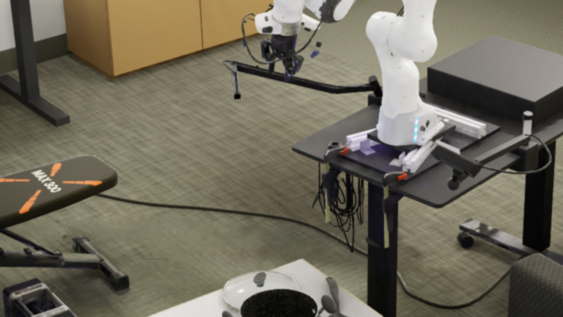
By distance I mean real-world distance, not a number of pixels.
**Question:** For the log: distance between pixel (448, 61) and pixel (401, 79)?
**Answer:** Looks like 0.60 m.

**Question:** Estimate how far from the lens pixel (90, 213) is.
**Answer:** Looks like 6.02 m.

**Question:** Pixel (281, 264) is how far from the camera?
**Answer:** It's 5.62 m away.

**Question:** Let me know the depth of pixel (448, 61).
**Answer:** 5.12 m, roughly.

